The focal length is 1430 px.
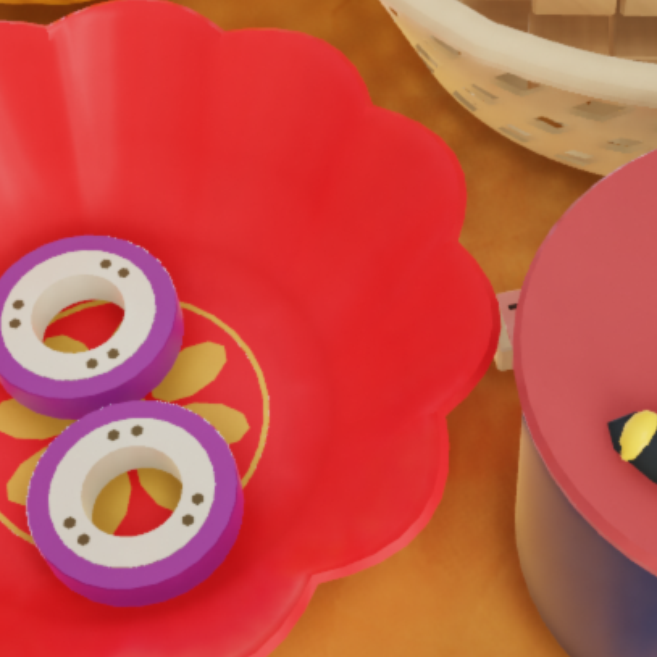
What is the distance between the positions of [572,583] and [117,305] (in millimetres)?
160

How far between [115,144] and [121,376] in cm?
7.0

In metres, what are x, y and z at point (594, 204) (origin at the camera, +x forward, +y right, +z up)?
(0.302, 0.056, 0.026)

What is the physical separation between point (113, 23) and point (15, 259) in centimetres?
7.1

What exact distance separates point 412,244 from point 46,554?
11.8 cm

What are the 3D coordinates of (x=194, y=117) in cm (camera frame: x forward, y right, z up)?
(39.4, -3.6, 5.7)

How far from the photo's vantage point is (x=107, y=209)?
1.331 feet

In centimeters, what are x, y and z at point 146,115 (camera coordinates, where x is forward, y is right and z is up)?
(39.8, -5.0, 5.8)

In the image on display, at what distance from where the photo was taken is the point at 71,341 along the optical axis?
1.295 ft

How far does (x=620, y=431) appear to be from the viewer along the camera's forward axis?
0.882 ft

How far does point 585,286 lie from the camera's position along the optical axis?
11.45 inches

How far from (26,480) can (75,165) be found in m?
0.090

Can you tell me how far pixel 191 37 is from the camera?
1.261 ft

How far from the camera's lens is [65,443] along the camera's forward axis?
14.26 inches

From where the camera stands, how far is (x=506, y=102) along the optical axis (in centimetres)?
38.2

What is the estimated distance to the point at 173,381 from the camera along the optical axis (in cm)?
38.5

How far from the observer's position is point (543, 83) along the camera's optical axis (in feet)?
1.120

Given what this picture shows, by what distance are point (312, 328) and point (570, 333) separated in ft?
0.377
